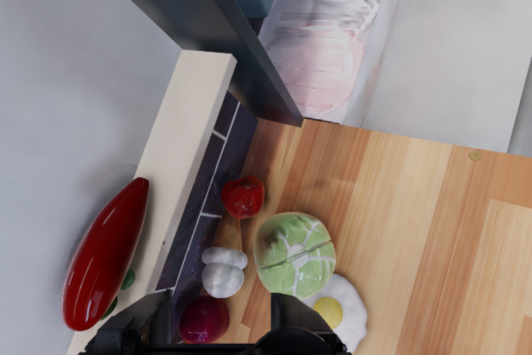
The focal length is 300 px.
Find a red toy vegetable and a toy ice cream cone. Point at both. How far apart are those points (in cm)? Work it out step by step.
Red toy vegetable: pixel (237, 195), depth ≈ 25.9 cm
Toy ice cream cone: pixel (228, 238), depth ≈ 26.5 cm
Difference in the image plane ≈ 4.0 cm
Depth difference = 26.5 − 25.9 = 0.6 cm
Straight-line distance = √(difference in the image plane² + depth difference²) = √(4.0² + 0.6²) = 4.0 cm
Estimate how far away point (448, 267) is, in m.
0.217
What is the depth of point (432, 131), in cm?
36.3
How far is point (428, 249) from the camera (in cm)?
22.4
